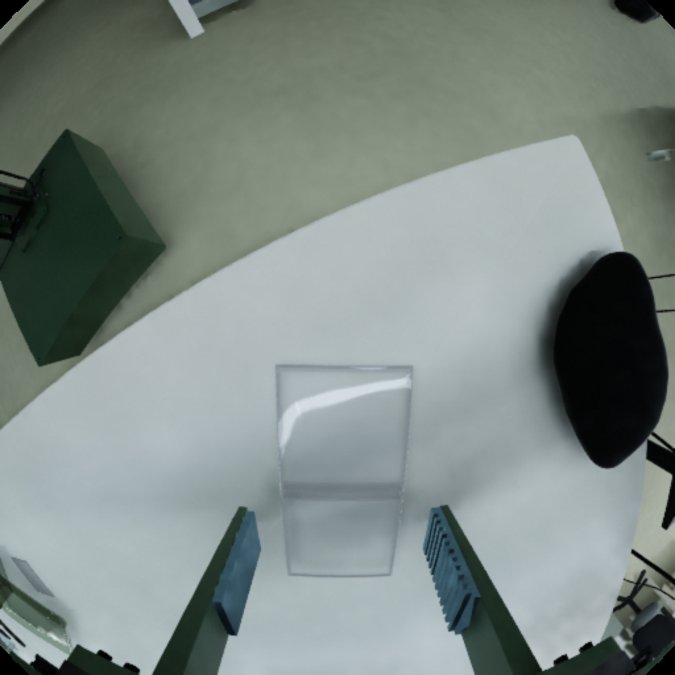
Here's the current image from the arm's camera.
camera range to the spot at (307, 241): 10.9 centimeters
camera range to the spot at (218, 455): 12.0 centimeters
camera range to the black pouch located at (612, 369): 9.5 centimeters
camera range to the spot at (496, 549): 12.9 centimeters
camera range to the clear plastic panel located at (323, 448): 11.6 centimeters
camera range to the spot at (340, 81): 76.2 centimeters
